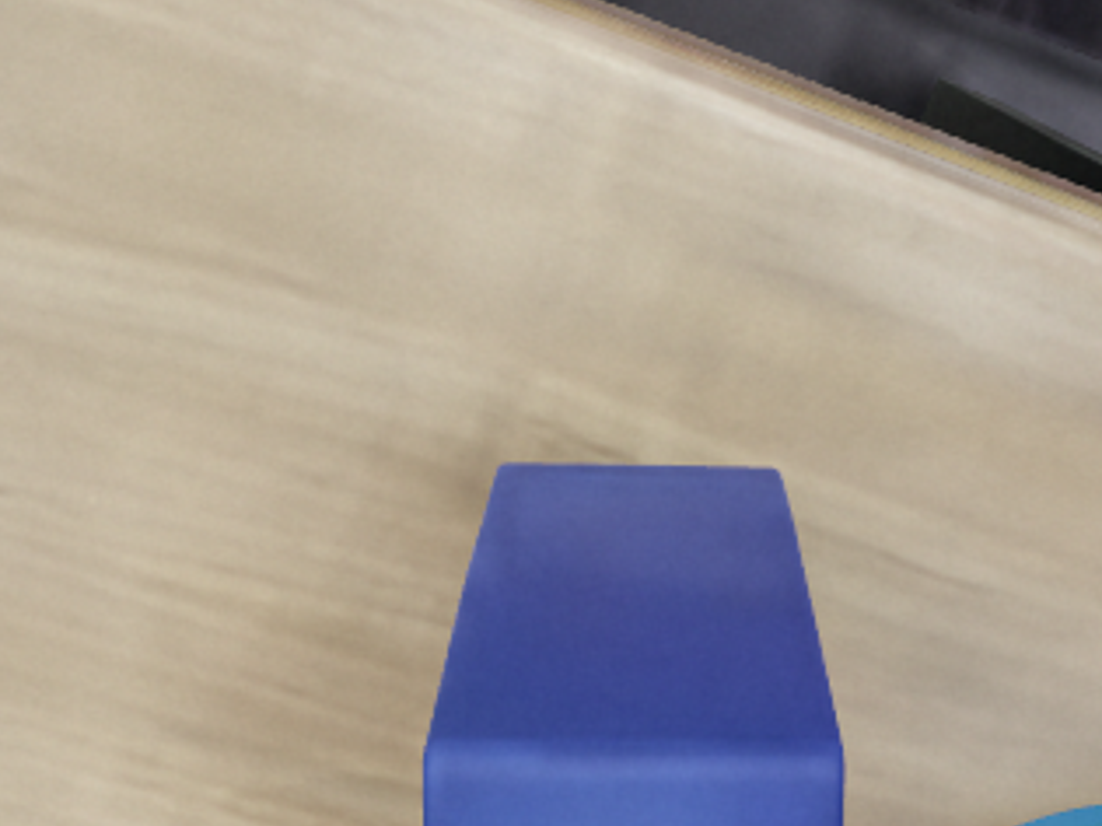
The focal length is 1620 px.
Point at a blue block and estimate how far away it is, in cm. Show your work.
Location: (697, 726)
Edges: (424, 824), (843, 824)
Apparent span = 843 - 424 = 419 px
Physical span ≈ 3.6 cm
Depth = focal length · physical span / apparent span = 1620 · 3.6 / 419 = 13.9 cm
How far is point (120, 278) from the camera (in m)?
0.239
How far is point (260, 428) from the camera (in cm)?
24.5
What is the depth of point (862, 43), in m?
1.202
